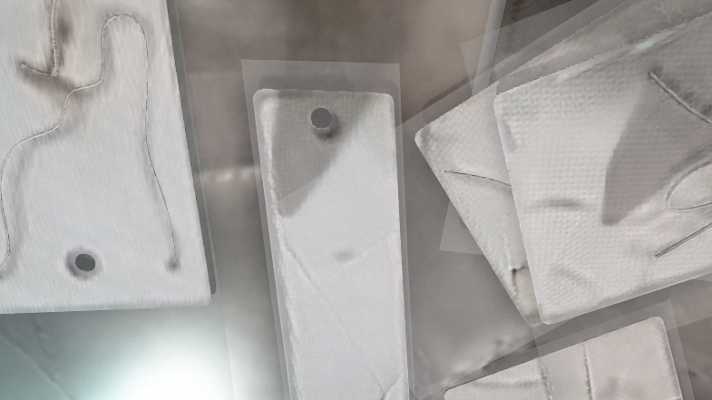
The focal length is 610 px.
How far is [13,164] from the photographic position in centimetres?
13.2

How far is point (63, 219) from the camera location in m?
0.136

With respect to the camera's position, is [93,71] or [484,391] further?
[484,391]

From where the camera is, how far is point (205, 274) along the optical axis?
14.1 centimetres

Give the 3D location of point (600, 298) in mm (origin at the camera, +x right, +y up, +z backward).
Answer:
(57, -23, -138)

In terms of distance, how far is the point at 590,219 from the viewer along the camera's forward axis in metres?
0.132

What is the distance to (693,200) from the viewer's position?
0.131 metres

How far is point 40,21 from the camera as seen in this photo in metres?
0.123

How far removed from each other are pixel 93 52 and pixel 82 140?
0.062 ft

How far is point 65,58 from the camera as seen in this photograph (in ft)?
0.411

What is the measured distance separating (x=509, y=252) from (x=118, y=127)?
0.295 feet

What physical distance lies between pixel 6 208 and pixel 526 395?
0.432ft

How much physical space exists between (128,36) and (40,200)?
42 mm

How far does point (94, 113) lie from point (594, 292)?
0.383ft

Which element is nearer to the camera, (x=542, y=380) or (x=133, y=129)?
(x=133, y=129)

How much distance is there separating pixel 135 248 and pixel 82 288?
0.055 ft

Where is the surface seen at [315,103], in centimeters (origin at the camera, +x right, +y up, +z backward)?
(-0.9, 2.0, -12.9)

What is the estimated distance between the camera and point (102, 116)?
12.9cm

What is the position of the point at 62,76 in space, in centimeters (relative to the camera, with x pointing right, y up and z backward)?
(-6.0, 2.5, -12.6)

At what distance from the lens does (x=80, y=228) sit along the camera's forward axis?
0.137 meters

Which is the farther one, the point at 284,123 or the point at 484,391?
the point at 484,391
